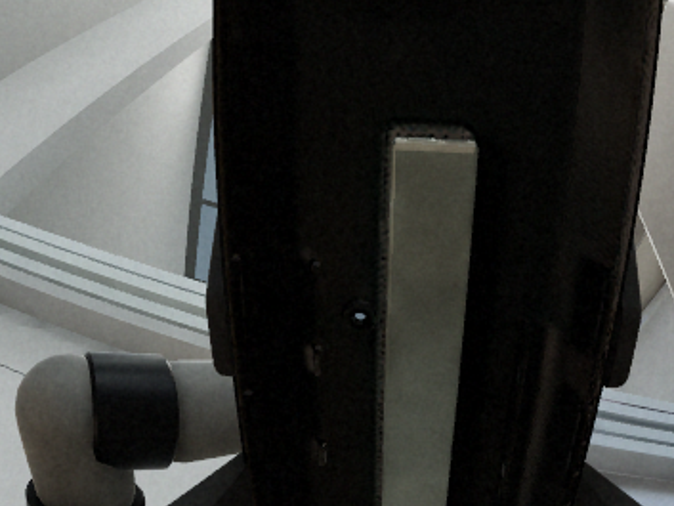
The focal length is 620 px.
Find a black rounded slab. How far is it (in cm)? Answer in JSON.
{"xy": [487, 84], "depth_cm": 8.5}
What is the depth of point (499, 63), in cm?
8.4
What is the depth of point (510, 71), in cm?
8.4
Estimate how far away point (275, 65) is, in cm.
8.3
